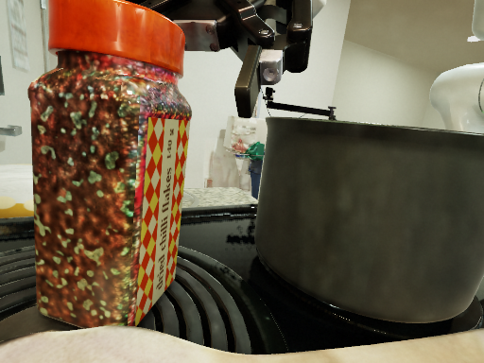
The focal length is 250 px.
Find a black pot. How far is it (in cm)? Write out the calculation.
Pixel: (316, 212)
Edges: (363, 315), (380, 124)
Span in the image = sqrt((380 - 363)**2 + (315 - 124)**2) = 192 px
Physical span ~ 10.8 cm
Distance = focal length * physical span / span in the image = 250 * 10.8 / 192 = 14.1 cm
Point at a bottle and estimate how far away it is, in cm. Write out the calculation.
Pixel: (98, 247)
Edges: (107, 54), (118, 325)
Span in the image = sqrt((118 - 107)**2 + (325 - 54)**2) = 271 px
Physical span ~ 11.7 cm
Distance = focal length * physical span / span in the image = 250 * 11.7 / 271 = 10.8 cm
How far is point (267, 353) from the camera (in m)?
0.131
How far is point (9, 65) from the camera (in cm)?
98.6
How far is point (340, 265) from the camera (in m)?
0.146
